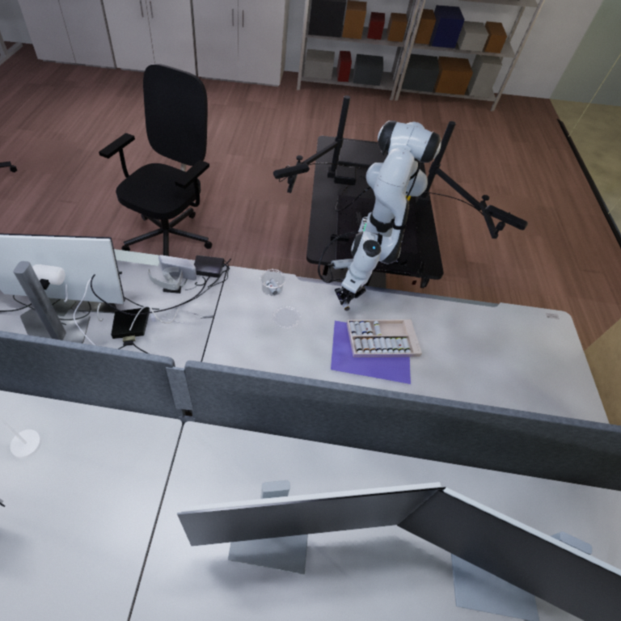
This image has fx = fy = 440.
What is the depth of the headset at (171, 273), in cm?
204.5
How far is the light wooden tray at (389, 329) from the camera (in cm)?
188.3
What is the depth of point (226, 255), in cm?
321.2
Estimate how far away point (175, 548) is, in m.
1.39
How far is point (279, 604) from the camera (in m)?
1.31
